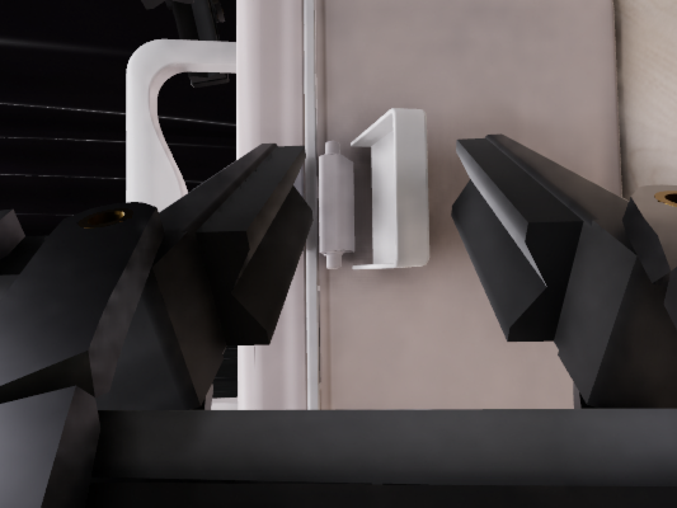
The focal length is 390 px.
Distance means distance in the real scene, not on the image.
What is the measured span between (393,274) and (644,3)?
141mm

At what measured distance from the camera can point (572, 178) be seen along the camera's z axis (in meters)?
0.064

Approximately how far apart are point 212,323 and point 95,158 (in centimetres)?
175.3

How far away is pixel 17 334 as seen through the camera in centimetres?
2.9

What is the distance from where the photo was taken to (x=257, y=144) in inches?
5.40

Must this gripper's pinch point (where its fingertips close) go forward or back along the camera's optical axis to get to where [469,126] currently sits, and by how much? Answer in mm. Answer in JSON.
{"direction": "forward", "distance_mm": 36}

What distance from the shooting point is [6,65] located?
1271mm

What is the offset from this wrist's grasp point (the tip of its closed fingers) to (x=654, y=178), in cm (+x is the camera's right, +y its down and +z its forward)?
(10.5, -0.8, 3.0)

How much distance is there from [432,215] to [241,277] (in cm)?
9.1

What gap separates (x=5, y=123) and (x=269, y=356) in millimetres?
1776

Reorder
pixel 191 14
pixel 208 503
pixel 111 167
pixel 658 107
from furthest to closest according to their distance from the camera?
pixel 111 167, pixel 191 14, pixel 658 107, pixel 208 503

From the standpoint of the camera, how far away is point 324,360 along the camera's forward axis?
13.2 centimetres

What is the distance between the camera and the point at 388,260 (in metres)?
0.123

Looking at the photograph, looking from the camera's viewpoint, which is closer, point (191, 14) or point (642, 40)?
point (642, 40)

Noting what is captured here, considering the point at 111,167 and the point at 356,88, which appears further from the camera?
the point at 111,167

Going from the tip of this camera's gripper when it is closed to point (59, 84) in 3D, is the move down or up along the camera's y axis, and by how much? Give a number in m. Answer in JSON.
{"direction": "up", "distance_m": 0.523}

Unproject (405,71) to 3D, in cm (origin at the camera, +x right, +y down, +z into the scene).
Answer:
(2.5, -6.7, 14.1)

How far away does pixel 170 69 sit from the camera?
0.209 metres

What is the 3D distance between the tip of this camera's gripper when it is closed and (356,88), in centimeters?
5.1

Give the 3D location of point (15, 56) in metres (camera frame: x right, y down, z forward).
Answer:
(-0.991, -0.609, 1.249)

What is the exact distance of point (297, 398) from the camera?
0.131m

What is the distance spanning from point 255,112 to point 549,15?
12.1 cm

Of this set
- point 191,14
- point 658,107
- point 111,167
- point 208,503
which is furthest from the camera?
point 111,167

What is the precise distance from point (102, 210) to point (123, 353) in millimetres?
19

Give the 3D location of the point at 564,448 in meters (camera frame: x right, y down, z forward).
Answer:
(0.014, 0.012, 0.023)

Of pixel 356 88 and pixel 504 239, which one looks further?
pixel 356 88

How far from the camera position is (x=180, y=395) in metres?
0.056
